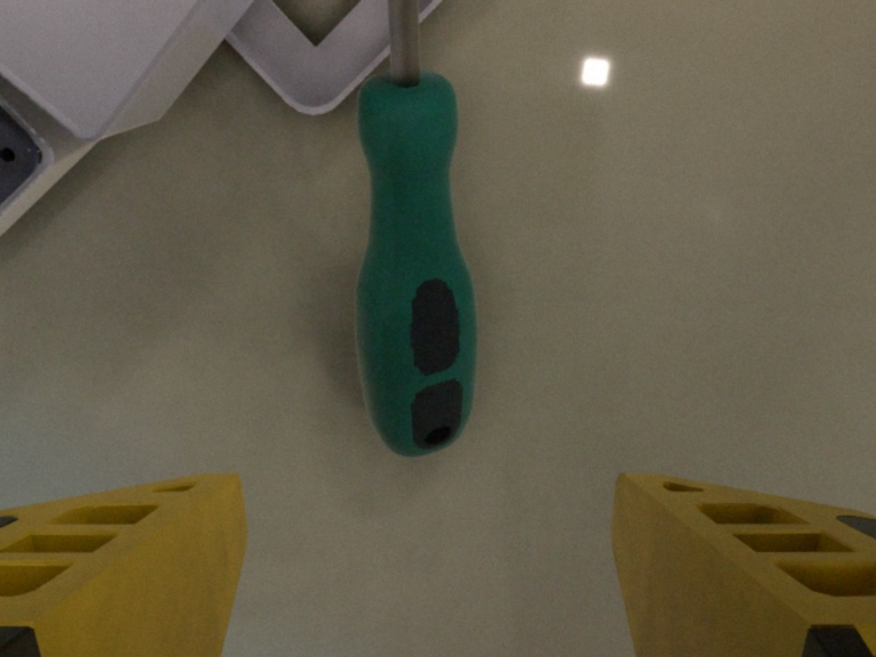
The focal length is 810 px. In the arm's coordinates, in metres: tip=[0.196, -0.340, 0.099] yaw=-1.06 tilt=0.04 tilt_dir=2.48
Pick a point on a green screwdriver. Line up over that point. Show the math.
Green screwdriver: at (405, 381)
Going straight down, the gripper lands at: (441, 347)
Error right in the image ≈ -0.008 m
Error up in the image ≈ -0.009 m
Image right, in the arm's axes = (cos(yaw), sin(yaw)) = (cos(-1.06), sin(-1.06)) = (0.489, -0.872)
Image up, in the arm's axes = (-sin(yaw), cos(yaw)) = (0.872, 0.489)
Move = error right * image right + error up * image up = -0.008 * (0.489, -0.872) + (-0.009) * (0.872, 0.489) = (-0.012, 0.003) m
Target = tip + move = (0.196, -0.340) + (-0.012, 0.003) = (0.184, -0.337) m
Distance to move = sqrt((-0.012)^2 + 0.003^2) = 0.012 m
Lined up to begin with (within 0.02 m)? 0.012 < 0.02, so yes
